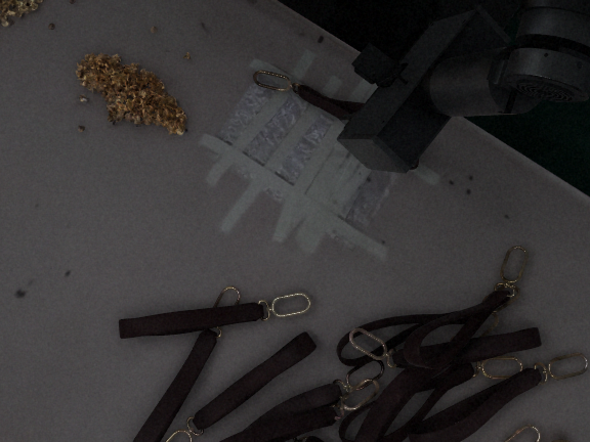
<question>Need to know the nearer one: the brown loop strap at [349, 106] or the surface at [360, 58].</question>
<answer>surface at [360, 58]</answer>
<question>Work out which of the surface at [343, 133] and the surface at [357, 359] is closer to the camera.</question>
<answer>surface at [343, 133]</answer>
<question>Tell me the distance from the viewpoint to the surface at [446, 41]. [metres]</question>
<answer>0.620</answer>
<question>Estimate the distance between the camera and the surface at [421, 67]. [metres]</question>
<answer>0.626</answer>
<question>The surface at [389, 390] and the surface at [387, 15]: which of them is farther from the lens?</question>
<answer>surface at [387, 15]</answer>
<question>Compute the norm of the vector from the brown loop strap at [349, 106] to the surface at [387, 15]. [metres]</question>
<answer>0.686</answer>
